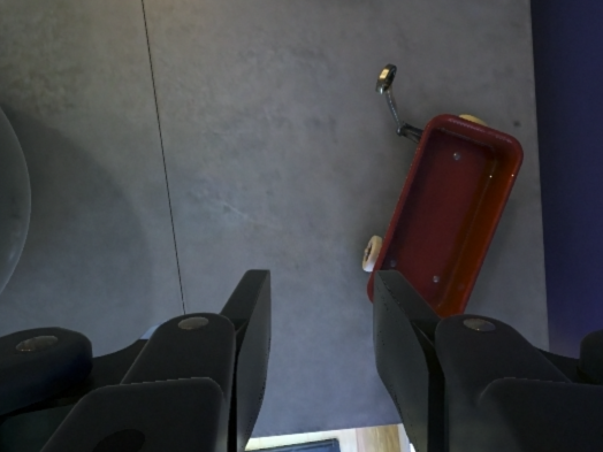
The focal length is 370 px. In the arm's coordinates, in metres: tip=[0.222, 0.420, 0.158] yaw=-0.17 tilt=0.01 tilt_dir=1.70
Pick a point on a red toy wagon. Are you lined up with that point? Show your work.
Red toy wagon: at (447, 204)
Spot straight below the gripper: (314, 237)
Error right in the picture ≈ 0.069 m
Error up in the picture ≈ 0.022 m
Picture right, in the arm's axes = (cos(yaw), sin(yaw)) = (cos(-0.17), sin(-0.17)) = (0.986, -0.169)
Picture up, in the arm's axes = (-sin(yaw), cos(yaw)) = (0.169, 0.986)
Move = error right * picture right + error up * picture up = 0.069 * (0.986, -0.169) + 0.022 * (0.169, 0.986) = (0.072, 0.010) m
New position = tip + move = (0.222, 0.420) + (0.072, 0.010) = (0.294, 0.430) m
Distance to move = sqrt(0.072^2 + 0.010^2) = 0.073 m
Lined up (within 0.02 m)? 0.073 >= 0.02, so no
